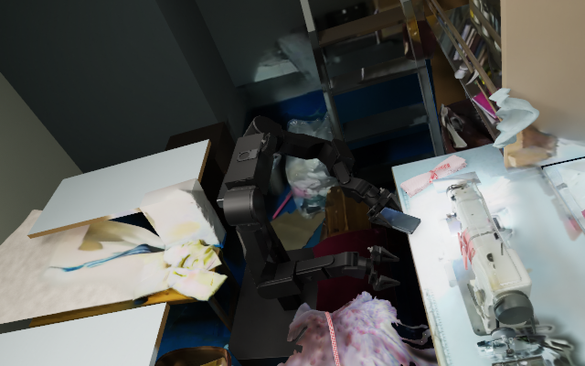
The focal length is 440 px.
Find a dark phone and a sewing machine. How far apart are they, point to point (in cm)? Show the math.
Dark phone: pixel (398, 218), depth ≈ 165.1 cm
Sewing machine: pixel (514, 310), depth ≈ 108.9 cm
Gap in the image plane ≈ 23.7 cm
Depth gap = 165.1 − 108.9 = 56.2 cm
Straight-line distance = √(gap in the image plane² + depth gap²) = √(23.7² + 56.2²) = 61.0 cm
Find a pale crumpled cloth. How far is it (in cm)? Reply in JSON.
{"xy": [174, 272], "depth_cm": 215.0}
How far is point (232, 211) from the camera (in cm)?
141.1
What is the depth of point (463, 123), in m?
2.438
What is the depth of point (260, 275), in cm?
161.1
